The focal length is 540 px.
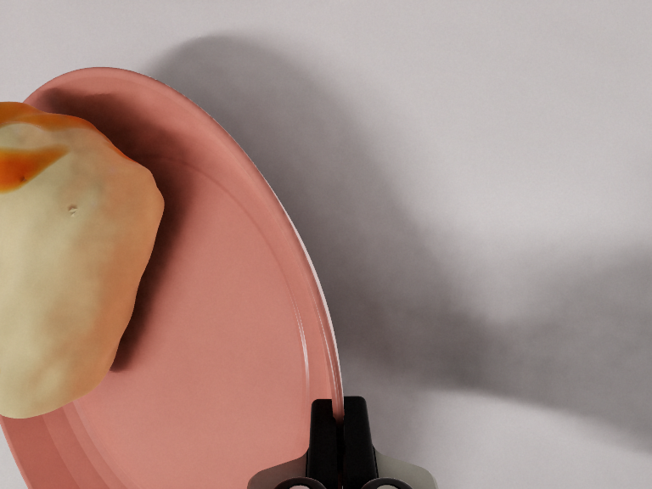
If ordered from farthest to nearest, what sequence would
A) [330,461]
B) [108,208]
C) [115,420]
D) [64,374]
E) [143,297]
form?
[115,420], [143,297], [64,374], [108,208], [330,461]

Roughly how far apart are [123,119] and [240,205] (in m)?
0.057

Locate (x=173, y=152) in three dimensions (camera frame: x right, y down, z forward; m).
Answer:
(-0.053, -0.032, 0.187)

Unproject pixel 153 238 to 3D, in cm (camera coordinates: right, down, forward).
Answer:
(-6.0, -0.2, 18.5)

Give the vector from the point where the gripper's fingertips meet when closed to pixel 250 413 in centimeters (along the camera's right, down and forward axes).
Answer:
(-2.9, 0.7, 3.7)

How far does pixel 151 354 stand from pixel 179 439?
35 mm

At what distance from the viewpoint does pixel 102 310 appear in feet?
0.591

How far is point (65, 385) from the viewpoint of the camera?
0.626ft

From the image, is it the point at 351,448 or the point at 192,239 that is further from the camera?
the point at 192,239

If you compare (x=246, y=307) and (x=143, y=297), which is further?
(x=143, y=297)

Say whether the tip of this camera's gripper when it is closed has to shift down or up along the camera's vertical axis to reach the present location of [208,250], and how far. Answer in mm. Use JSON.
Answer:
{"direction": "up", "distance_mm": 48}

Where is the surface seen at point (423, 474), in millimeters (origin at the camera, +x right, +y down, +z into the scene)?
(21, 49, 115)

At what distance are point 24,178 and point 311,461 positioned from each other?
0.367 feet

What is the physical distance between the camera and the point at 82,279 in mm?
165

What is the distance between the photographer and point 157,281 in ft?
0.665

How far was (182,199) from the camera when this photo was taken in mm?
188

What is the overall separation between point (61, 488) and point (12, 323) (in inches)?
4.27

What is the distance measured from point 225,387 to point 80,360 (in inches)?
2.04

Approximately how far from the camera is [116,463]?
9.31 inches

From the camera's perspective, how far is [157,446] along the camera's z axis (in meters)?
0.217

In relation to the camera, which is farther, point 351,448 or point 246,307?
point 246,307

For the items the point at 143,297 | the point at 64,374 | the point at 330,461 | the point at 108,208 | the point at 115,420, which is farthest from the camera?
the point at 115,420

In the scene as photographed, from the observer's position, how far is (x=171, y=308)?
0.657 feet

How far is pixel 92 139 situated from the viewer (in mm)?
173

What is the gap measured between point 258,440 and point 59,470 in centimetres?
11.6

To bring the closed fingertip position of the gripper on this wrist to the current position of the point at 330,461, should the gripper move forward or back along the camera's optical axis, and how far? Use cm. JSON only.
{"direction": "back", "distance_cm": 3.1}

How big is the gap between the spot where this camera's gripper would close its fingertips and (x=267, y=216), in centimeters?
6.5
